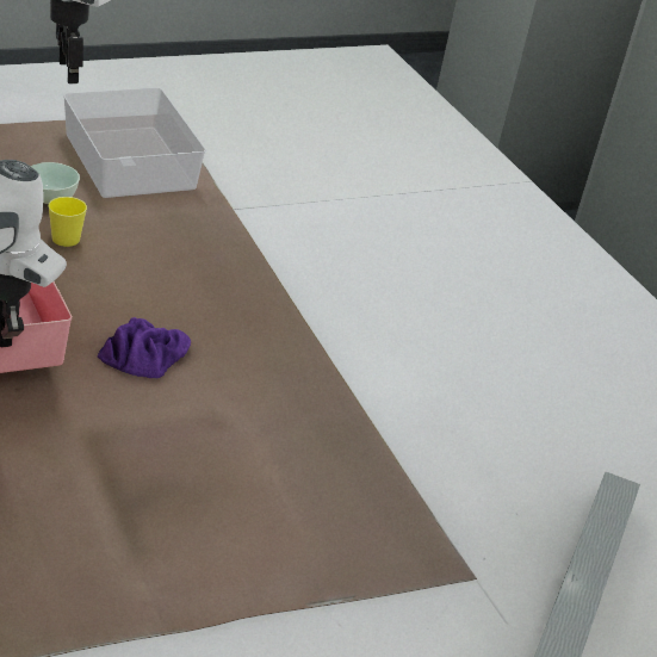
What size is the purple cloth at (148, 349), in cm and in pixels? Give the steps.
True span ≈ 13.9 cm
Edge pixels: (108, 337), (178, 359)
Apparent span = √((178 − 108)² + (359 − 337)²) = 73 px
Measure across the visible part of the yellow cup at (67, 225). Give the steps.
True span ≈ 10.4 cm
Edge pixels: (67, 197), (67, 246)
Apparent span = 246 − 197 = 49 px
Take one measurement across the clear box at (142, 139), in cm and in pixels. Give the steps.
True span ≈ 27.9 cm
Edge pixels: (74, 146), (195, 135)
Apparent span = √((195 − 74)² + (146 − 135)²) = 121 px
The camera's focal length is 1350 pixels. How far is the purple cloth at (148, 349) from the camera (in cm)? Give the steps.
Distance = focal length × true span ÷ apparent span = 1350 × 13.9 ÷ 73 = 257.1 cm
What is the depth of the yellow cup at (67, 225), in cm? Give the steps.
Distance = focal length × true span ÷ apparent span = 1350 × 10.4 ÷ 49 = 286.5 cm
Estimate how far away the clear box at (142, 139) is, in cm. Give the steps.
Distance = focal length × true span ÷ apparent span = 1350 × 27.9 ÷ 121 = 311.3 cm
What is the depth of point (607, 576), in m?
2.058
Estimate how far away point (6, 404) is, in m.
2.324
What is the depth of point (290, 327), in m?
2.602
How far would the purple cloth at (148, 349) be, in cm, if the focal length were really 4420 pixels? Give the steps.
Distance = focal length × true span ÷ apparent span = 4420 × 13.9 ÷ 73 = 841.6 cm
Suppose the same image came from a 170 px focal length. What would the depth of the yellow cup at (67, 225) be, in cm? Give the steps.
Distance = focal length × true span ÷ apparent span = 170 × 10.4 ÷ 49 = 36.1 cm
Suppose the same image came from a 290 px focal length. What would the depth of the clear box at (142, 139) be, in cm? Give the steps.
Distance = focal length × true span ÷ apparent span = 290 × 27.9 ÷ 121 = 66.9 cm
